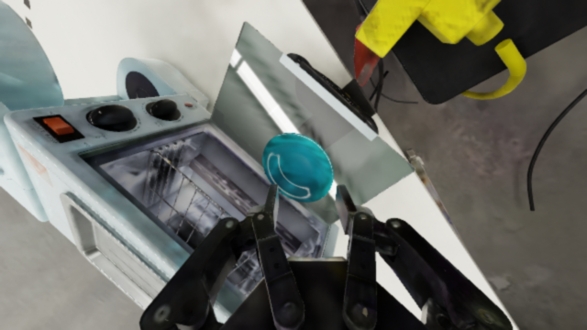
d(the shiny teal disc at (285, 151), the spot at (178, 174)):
8.0 inches
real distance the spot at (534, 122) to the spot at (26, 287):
78.9 inches
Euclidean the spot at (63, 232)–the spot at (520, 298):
75.2 inches
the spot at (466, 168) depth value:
33.8 inches
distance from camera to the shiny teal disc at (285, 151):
9.3 inches
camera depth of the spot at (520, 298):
40.3 inches
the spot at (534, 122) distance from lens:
27.9 inches
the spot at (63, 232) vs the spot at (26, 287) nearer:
the spot at (63, 232)
